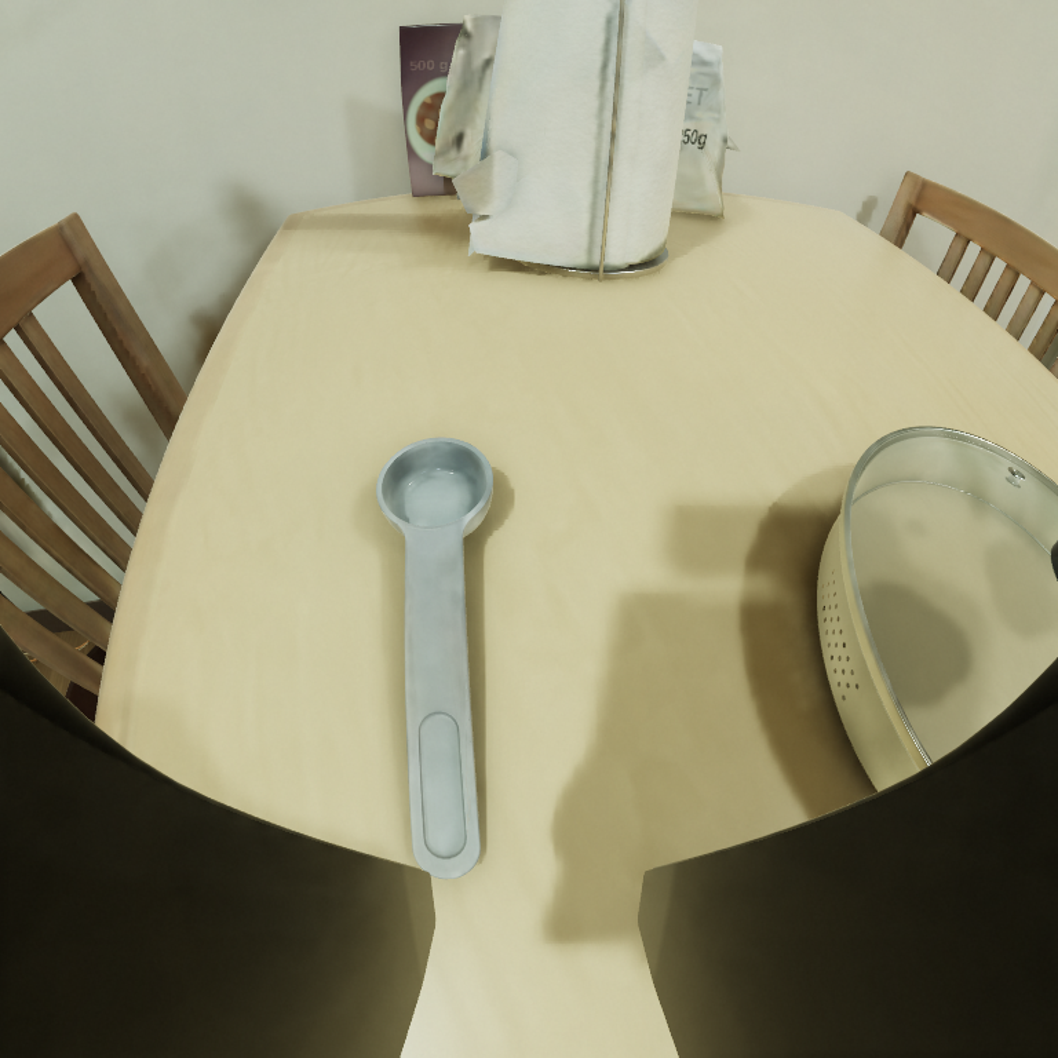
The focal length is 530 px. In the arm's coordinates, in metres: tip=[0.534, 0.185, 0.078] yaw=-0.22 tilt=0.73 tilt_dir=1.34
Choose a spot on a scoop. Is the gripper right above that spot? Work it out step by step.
Scoop: at (430, 489)
Going straight down, the gripper lands at: (530, 894)
Offset right in the image ≈ -0.039 m
Offset up in the image ≈ 0.140 m
Image right, in the arm's axes = (cos(yaw), sin(yaw)) = (cos(-0.22), sin(-0.22)) = (0.976, -0.218)
Image up, in the arm's axes = (-sin(yaw), cos(yaw)) = (0.218, 0.976)
Move = offset right × image right + offset up × image up = -0.039 × (0.976, -0.218) + 0.140 × (0.218, 0.976) = (-0.008, 0.145) m
Goal = tip + move = (0.534, 0.185) + (-0.008, 0.145) = (0.526, 0.330) m
Distance to move = √((-0.008)² + 0.145²) = 0.145 m
Lined up (within 0.02 m)? 0.145 ≥ 0.02, so no
